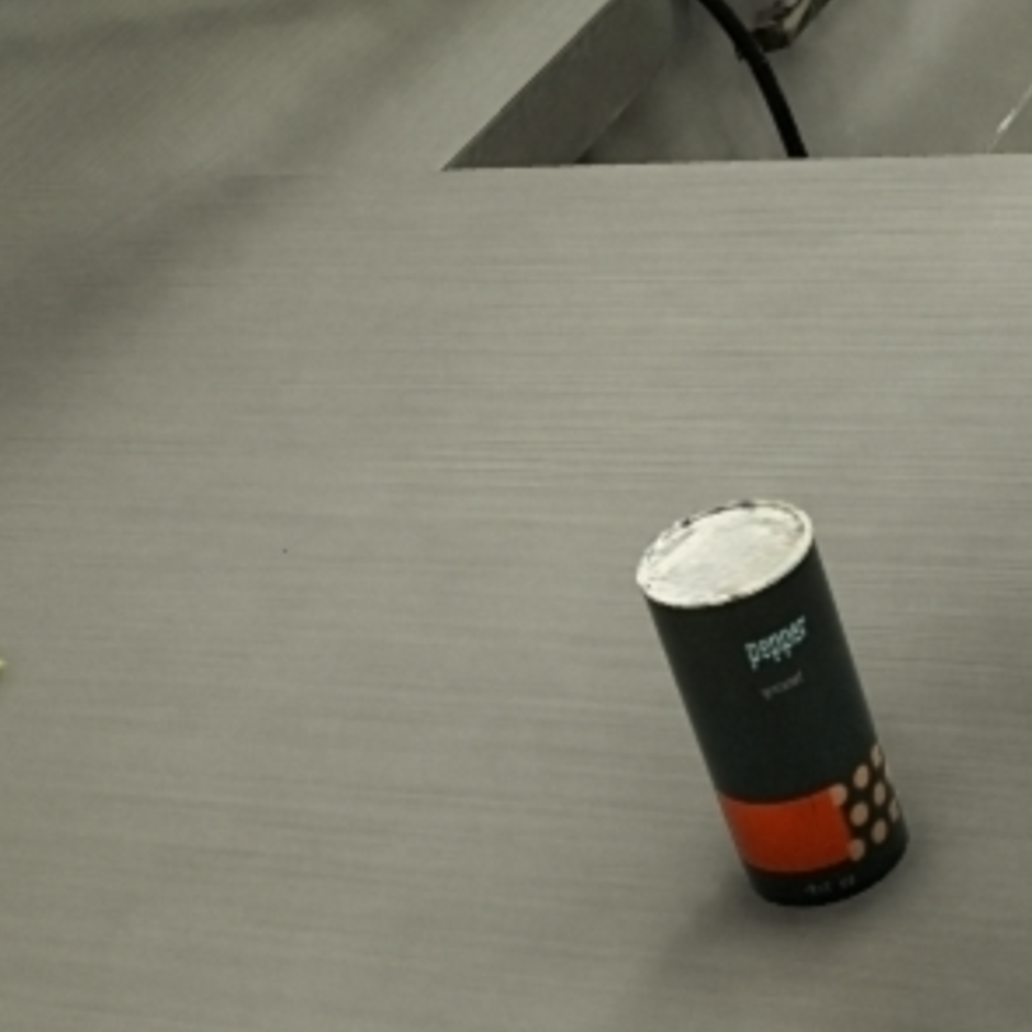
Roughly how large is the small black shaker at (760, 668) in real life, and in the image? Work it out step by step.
Real size ≈ 9.5 cm
Edge pixels: (709, 507), (836, 902)
Apparent size = √((836 - 709)² + (902 - 507)²) = 415 px
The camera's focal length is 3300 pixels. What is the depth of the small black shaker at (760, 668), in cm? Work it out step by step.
Distance from the camera = focal length · real size / apparent size = 3300 · 9.5 / 415 = 75.5 cm
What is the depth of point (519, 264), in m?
1.08
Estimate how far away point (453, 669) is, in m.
0.89
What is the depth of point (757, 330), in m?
1.00
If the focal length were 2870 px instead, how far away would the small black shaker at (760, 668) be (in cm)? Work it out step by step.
Distance from the camera = focal length · real size / apparent size = 2870 · 9.5 / 415 = 65.7 cm
